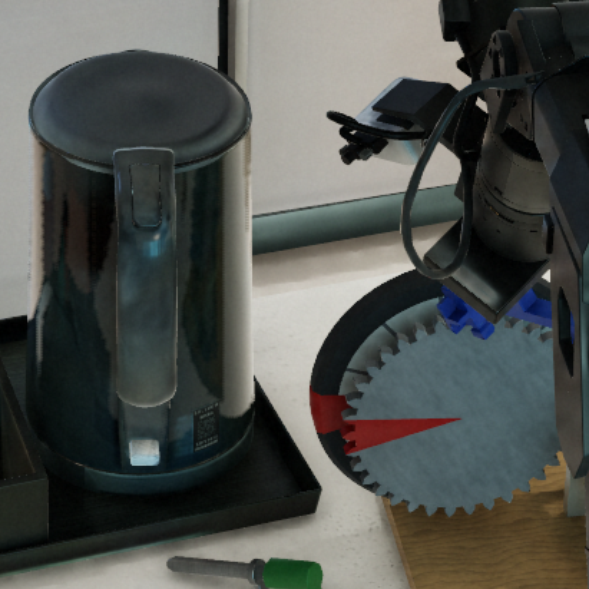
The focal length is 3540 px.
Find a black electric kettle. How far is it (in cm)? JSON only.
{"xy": [139, 278], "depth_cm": 205.1}
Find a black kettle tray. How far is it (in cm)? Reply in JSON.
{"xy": [277, 492], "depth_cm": 222.3}
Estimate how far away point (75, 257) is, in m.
2.121
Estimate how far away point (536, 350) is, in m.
2.119
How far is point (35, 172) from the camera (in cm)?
212.2
